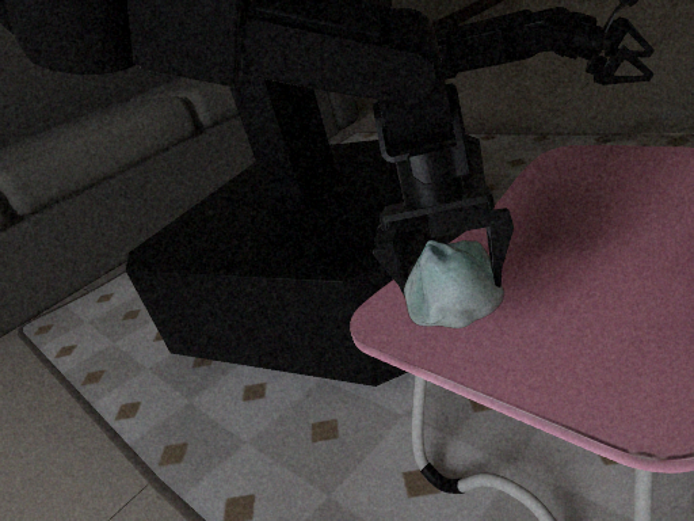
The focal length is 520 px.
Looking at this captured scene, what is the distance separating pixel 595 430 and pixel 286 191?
0.726 metres

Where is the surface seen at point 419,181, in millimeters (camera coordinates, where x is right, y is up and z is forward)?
(64, 70, 457)

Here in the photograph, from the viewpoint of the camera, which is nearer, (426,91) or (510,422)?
(426,91)

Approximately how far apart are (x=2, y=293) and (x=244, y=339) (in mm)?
961

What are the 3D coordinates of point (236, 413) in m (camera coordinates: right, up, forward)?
(-0.199, -0.275, 0.939)

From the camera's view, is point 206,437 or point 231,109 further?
point 231,109

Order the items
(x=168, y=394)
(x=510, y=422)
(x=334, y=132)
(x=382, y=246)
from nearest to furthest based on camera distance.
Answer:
(x=382, y=246) < (x=510, y=422) < (x=168, y=394) < (x=334, y=132)

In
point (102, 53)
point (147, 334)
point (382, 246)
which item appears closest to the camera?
point (102, 53)

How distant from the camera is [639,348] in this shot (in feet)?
1.603

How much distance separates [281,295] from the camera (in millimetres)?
830

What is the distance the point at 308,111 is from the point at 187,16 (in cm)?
66.0

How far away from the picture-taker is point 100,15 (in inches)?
14.66

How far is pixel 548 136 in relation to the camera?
65.42 inches

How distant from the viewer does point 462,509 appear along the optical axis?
0.673m

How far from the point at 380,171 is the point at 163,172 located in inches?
38.78

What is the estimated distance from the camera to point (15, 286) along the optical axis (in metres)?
1.504

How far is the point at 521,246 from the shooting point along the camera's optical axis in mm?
690

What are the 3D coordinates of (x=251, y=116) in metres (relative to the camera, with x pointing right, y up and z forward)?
(-0.175, 0.264, 0.954)

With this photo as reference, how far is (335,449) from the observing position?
2.657 feet

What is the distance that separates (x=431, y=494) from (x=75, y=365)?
2.957ft

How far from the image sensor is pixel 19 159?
1.500 meters

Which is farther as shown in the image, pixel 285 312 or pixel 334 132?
pixel 334 132

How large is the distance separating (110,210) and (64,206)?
13.7cm
